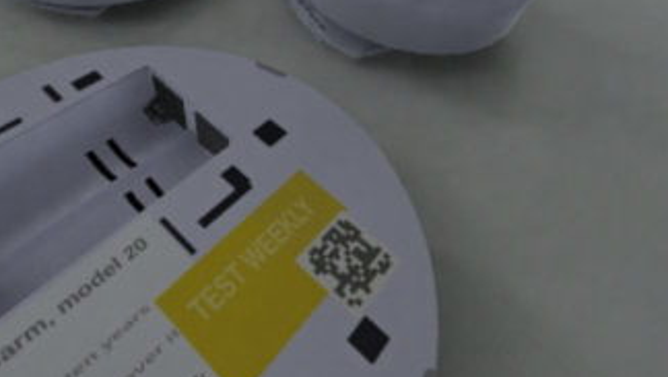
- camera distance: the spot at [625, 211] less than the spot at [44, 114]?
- no
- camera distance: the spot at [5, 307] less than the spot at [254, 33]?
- yes
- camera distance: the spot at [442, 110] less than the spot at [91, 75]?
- no
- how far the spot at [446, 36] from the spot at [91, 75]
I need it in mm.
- They're about 114 millimeters apart.
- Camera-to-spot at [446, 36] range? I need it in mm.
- It's 137 millimeters away.
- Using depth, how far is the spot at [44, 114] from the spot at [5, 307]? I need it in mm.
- It's about 35 millimeters.
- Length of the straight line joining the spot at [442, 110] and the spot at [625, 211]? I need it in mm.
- I get 64 millimeters.
